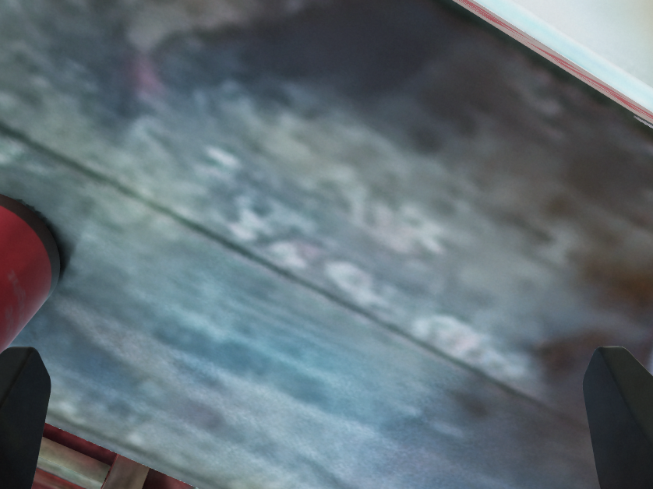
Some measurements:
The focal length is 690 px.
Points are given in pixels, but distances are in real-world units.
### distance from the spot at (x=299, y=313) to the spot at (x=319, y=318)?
0.4 inches

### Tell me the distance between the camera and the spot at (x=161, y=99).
10.2 inches

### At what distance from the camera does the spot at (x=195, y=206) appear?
10.8 inches

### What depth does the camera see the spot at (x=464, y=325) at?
11.6 inches

